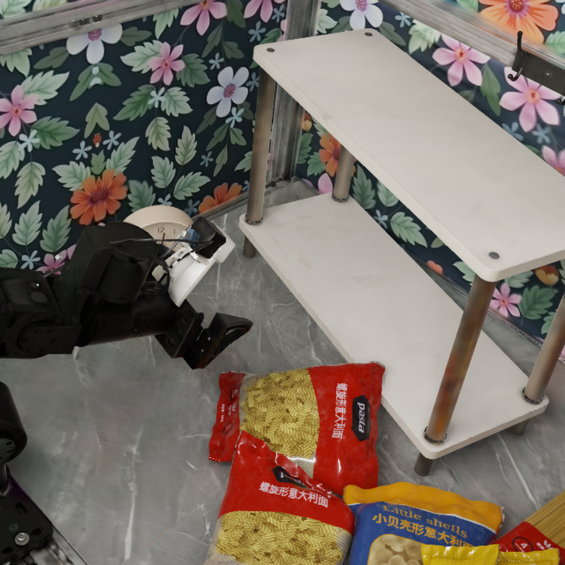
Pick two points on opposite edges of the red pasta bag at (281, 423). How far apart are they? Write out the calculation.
Real size ≈ 20.9 cm
Endpoints: (216, 419), (377, 429)
Size in pixels = √((377 - 216)² + (429 - 419)²) = 161 px
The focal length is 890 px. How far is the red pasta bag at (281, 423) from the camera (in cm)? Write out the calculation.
Distance = focal length · real size / size in pixels = 890 · 20.9 / 161 = 115.5 cm
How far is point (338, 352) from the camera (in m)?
1.27
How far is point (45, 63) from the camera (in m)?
1.16
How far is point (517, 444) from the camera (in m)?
1.18
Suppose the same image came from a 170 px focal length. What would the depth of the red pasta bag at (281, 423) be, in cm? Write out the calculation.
Distance = focal length · real size / size in pixels = 170 · 20.9 / 161 = 22.1 cm
